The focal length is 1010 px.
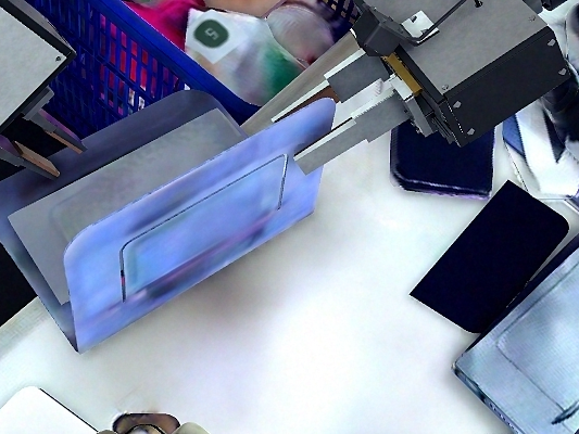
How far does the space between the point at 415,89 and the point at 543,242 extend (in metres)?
0.22

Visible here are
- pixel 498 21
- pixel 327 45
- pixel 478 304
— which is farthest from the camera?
pixel 327 45

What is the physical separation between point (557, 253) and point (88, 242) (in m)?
0.38

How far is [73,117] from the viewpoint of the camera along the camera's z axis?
1.36 meters

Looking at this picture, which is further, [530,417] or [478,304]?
[478,304]

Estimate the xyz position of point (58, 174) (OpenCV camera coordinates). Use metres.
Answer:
(-0.172, -0.032, 0.756)

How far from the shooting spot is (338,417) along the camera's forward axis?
0.70m

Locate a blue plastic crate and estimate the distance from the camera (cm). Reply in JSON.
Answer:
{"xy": [135, 26], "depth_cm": 100.3}

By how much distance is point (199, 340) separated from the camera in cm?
71.9

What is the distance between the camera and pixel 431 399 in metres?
0.72

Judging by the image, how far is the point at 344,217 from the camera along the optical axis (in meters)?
0.79

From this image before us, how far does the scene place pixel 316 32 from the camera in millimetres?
1299

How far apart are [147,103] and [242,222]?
46.0 centimetres

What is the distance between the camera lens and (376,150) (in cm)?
82.1

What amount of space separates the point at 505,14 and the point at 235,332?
0.29 meters

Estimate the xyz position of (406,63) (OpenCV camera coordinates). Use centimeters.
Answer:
(7.6, -9.9, 65.6)

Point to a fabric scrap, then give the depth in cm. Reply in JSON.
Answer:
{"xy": [557, 176], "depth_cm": 82.8}

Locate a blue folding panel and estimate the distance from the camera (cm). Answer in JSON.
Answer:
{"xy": [143, 231], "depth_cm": 62.6}

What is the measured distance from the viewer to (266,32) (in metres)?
1.29

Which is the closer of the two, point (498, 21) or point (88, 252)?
point (88, 252)
